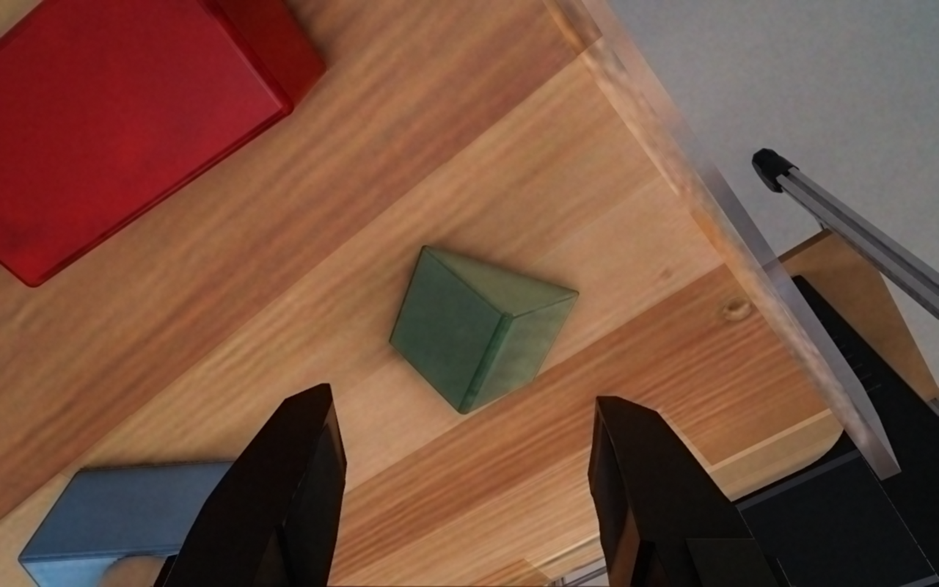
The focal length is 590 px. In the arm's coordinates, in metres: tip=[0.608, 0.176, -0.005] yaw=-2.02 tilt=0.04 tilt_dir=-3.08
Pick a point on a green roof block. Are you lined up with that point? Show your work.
Green roof block: at (468, 319)
Where the gripper would land: (470, 405)
Gap right in the image ≈ 0.000 m
Gap up in the image ≈ 0.020 m
Image right, in the arm's axes = (cos(yaw), sin(yaw)) = (cos(-2.02), sin(-2.02)) = (-0.434, -0.901)
Image up, in the arm's axes = (-sin(yaw), cos(yaw)) = (0.901, -0.434)
Move = gap right · image right + gap up · image up = 0.000 · (-0.434, -0.901) + 0.020 · (0.901, -0.434) = (0.018, -0.009) m
New position = tip + move = (0.608, 0.176) + (0.018, -0.009) = (0.626, 0.167) m
Length of the move = √(0.018² + (-0.009)²) = 0.02012 m
Lined up (within 0.02 m)? 0.02012 ≥ 0.02, so no
